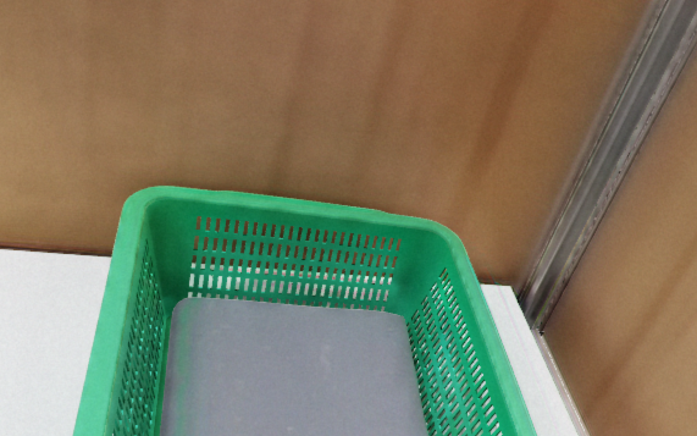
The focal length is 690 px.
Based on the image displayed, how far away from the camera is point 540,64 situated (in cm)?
58.4

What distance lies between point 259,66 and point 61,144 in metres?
0.163

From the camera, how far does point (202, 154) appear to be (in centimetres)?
59.9

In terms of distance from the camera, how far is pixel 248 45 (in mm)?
549

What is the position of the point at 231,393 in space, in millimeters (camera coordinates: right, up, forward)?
(-77, -122, 487)

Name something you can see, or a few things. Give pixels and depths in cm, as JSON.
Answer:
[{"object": "green plastic basket", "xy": [123, 392], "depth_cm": 42.4}]

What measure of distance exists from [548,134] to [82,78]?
15.09 inches

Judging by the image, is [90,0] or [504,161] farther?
[504,161]

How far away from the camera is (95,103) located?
0.564 m

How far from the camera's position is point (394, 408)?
0.500m

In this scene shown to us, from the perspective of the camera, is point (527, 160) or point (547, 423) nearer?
point (547, 423)

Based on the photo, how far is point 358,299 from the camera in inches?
24.19

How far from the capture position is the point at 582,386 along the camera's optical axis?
0.657 m

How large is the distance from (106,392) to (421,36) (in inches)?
13.61

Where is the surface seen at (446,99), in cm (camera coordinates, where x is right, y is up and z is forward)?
(8.7, 10.0, 59.4)

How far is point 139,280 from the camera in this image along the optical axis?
1.631 ft

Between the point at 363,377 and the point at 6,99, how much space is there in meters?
0.327
